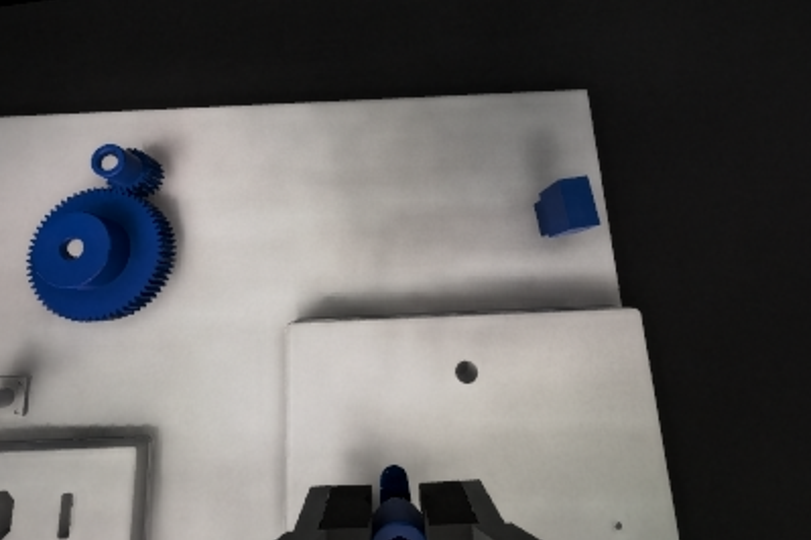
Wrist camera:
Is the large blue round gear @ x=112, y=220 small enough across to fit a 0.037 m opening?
No
